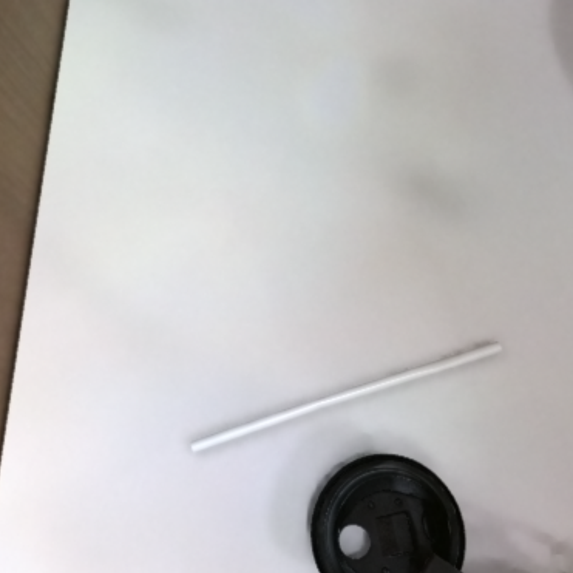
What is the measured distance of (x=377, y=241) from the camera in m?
0.46

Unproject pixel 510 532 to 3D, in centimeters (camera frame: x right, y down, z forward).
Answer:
(14.1, 15.4, 40.3)

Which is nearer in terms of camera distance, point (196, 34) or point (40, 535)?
point (40, 535)

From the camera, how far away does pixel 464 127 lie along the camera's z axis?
472mm

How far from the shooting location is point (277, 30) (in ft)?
1.65

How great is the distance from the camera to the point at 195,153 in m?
0.48

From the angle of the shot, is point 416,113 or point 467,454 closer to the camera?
point 467,454

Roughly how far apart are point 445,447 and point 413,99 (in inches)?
9.98

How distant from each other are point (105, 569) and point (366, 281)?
255 mm

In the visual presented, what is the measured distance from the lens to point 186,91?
49.5 cm

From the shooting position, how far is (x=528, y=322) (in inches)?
17.09

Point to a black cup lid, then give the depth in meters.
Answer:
(414, 519), 0.384 meters

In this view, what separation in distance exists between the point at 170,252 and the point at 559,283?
0.27 meters

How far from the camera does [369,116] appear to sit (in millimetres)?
480

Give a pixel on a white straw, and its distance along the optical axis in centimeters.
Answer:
[461, 357], 42.4 centimeters

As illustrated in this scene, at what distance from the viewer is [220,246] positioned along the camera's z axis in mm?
463

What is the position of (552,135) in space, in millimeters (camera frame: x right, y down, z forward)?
(194, -111, 466)

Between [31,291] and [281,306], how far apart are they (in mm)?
182
